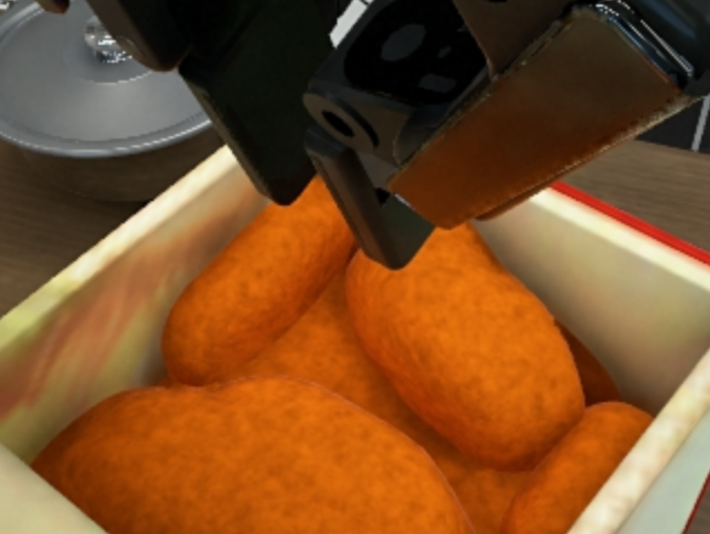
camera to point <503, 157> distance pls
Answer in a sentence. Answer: Its depth is about 98 mm.
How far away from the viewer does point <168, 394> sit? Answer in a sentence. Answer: Point <168, 394> sits about 220 mm away.
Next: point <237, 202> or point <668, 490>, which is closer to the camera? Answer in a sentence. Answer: Point <668, 490> is the nearer one.
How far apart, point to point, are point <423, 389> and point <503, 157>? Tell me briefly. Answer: 131 mm or so.
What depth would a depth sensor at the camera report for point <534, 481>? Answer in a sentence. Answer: It's 215 mm away.
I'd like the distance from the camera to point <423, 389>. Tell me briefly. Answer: 225 mm, roughly.
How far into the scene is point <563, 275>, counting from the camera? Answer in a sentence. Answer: The camera is 234 mm from point <563, 275>.
